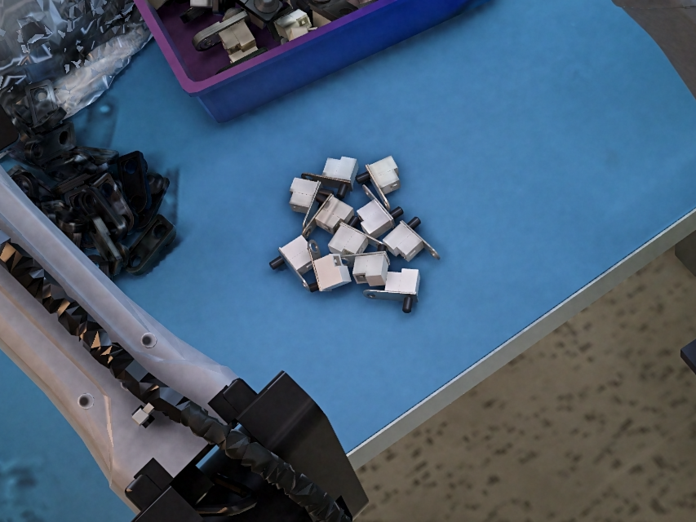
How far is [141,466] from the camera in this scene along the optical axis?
651 mm

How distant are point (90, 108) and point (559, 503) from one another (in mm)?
864

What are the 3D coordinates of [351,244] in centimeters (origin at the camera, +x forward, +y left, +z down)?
(120.9, -0.2, -1.2)

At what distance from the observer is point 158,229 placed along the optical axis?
124.1 centimetres

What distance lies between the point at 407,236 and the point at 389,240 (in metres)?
0.013

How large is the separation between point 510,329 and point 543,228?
0.263 ft

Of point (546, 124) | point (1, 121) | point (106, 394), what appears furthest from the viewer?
point (546, 124)

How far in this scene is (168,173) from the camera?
4.173 feet

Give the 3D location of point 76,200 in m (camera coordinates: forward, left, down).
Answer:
(1.260, 0.197, -0.044)

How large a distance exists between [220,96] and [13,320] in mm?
609

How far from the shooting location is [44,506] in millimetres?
1166

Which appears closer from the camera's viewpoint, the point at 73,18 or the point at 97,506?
the point at 97,506

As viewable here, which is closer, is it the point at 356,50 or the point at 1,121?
the point at 1,121

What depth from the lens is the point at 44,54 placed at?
52.26 inches

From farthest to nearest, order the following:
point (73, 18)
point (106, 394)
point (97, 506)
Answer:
point (73, 18), point (97, 506), point (106, 394)

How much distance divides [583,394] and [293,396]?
4.527 feet

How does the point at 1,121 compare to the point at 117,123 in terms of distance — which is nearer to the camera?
the point at 1,121

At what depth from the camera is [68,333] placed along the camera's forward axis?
2.160 feet

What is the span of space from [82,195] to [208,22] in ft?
0.583

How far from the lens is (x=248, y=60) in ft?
4.039

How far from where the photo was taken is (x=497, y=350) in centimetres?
117.1

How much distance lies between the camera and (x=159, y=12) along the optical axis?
4.383ft

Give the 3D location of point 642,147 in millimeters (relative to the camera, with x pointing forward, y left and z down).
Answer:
(1224, -207, -80)
